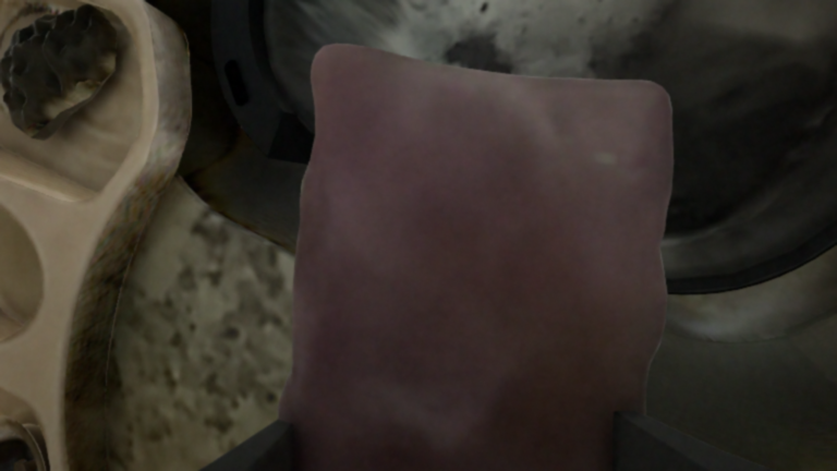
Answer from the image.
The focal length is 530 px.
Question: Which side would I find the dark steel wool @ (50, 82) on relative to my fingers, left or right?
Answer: left

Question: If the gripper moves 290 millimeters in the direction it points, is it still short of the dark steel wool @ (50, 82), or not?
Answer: No

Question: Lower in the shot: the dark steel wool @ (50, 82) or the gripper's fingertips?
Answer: The gripper's fingertips

